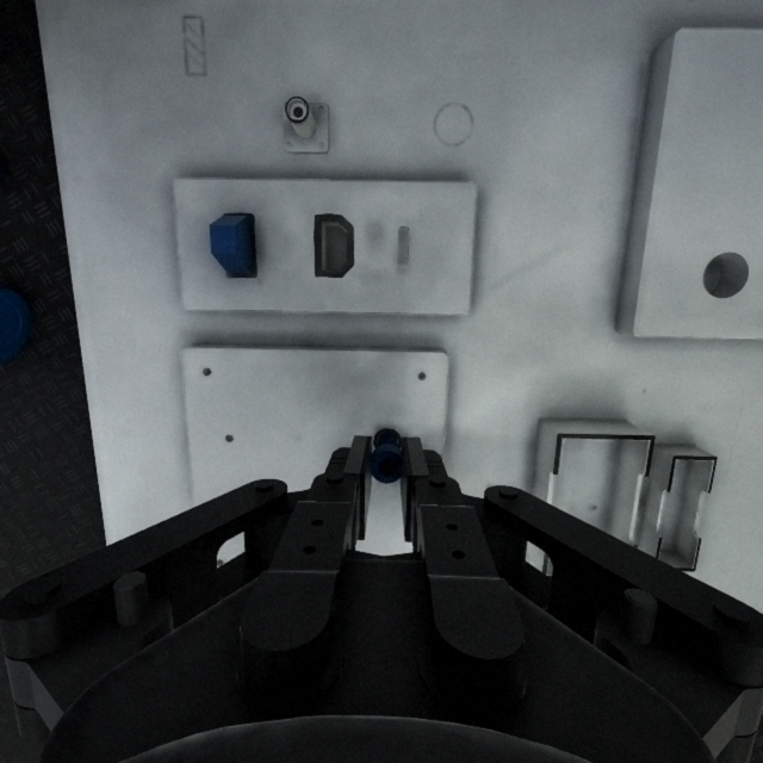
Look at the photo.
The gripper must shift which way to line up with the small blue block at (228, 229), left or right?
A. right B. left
B
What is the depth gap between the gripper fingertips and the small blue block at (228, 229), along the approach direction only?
0.8 centimeters
